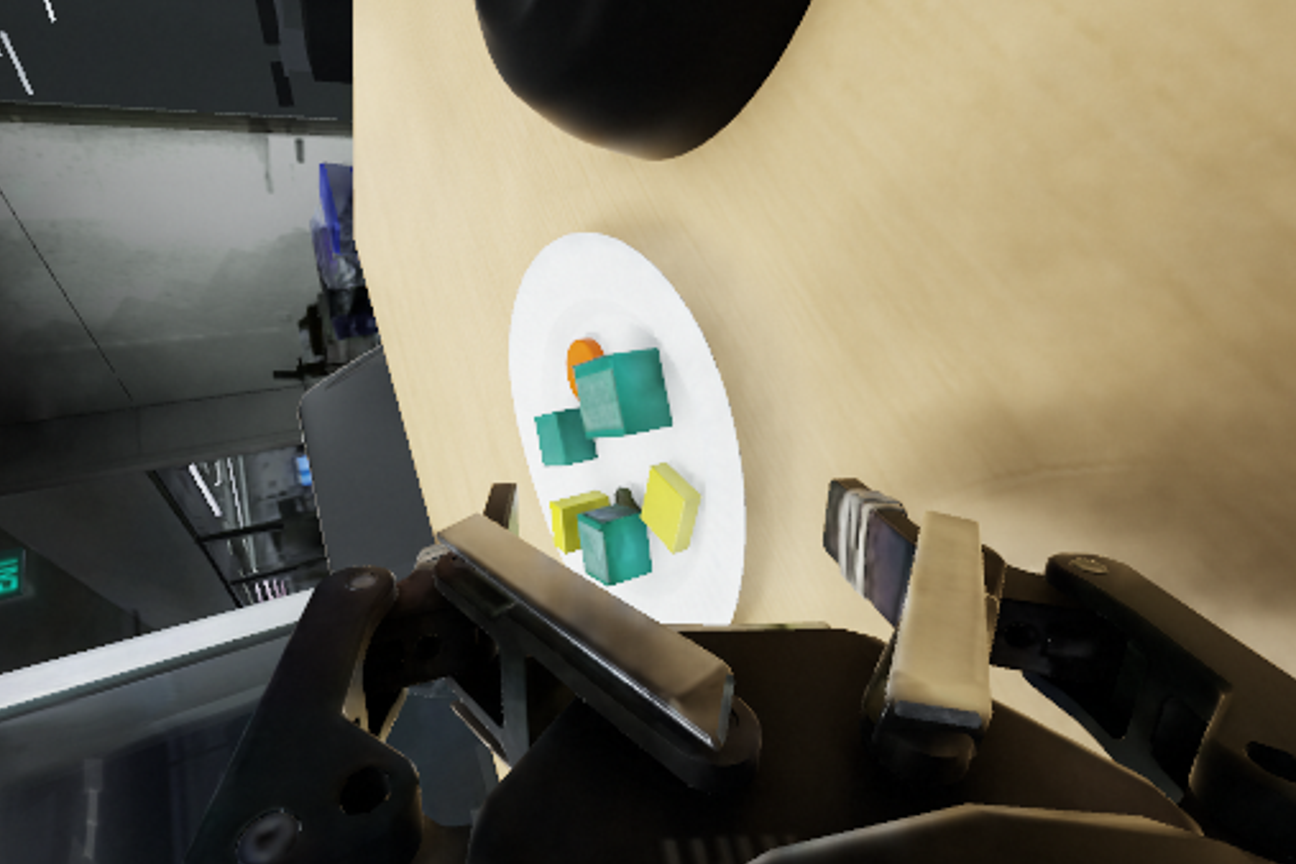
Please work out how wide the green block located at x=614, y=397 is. Approximately 4.3 cm.
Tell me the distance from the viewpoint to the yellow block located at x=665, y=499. It's roughly 26.3 cm from the lens.
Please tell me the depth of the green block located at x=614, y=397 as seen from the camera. Around 25.6 cm.
